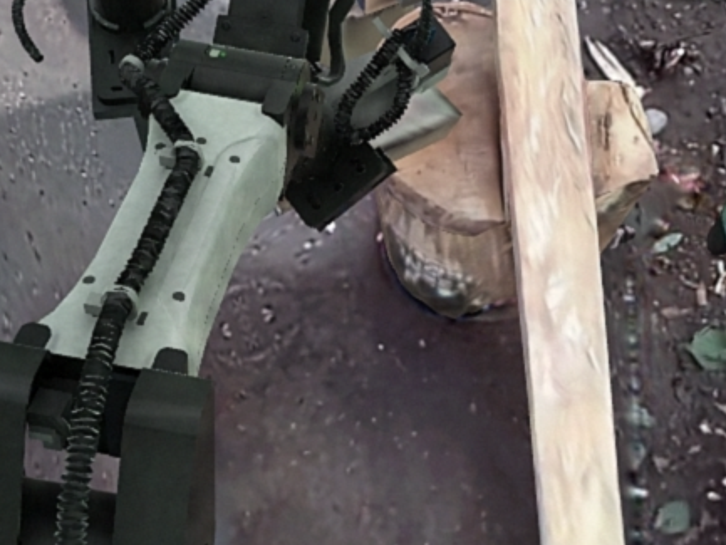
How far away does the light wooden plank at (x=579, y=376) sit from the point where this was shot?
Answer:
95.7 centimetres
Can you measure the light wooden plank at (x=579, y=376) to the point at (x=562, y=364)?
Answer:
1.8 centimetres
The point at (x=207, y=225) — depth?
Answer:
47.9 centimetres
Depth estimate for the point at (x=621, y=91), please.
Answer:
103.8 centimetres
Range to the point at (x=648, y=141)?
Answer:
101.4 centimetres
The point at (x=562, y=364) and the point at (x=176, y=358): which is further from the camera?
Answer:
the point at (x=562, y=364)
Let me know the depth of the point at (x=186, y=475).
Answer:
39.8 centimetres
